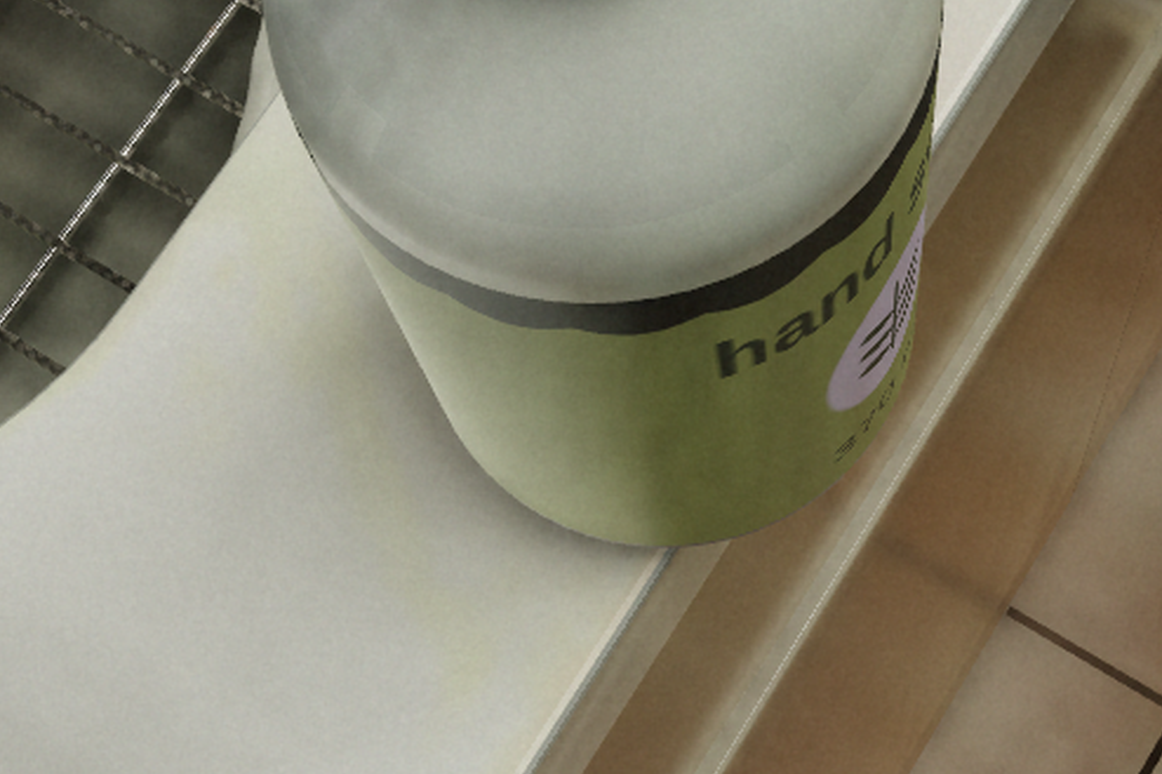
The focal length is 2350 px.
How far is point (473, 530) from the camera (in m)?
0.329
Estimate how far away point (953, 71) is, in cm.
34.5
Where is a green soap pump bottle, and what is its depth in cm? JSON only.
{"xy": [537, 45], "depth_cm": 21.2}
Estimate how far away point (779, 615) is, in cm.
55.5
